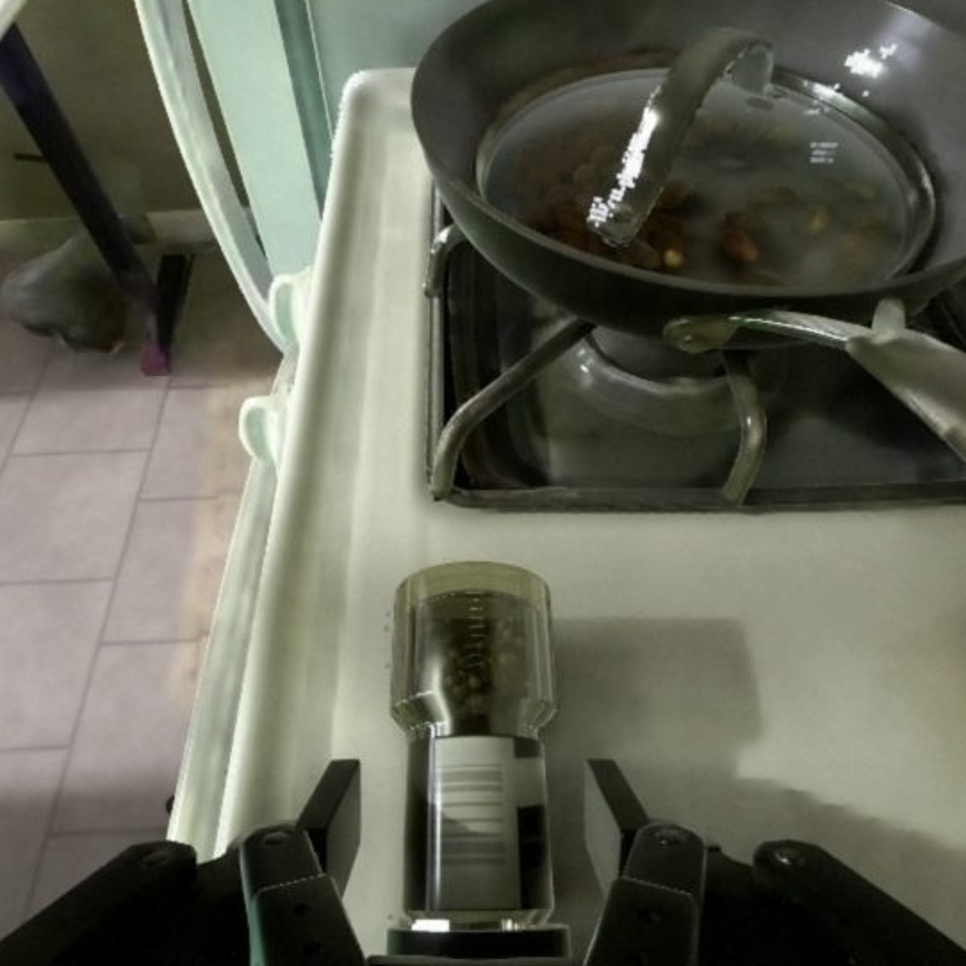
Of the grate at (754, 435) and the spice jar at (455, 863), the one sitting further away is the grate.
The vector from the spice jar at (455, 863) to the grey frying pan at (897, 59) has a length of 13 in.
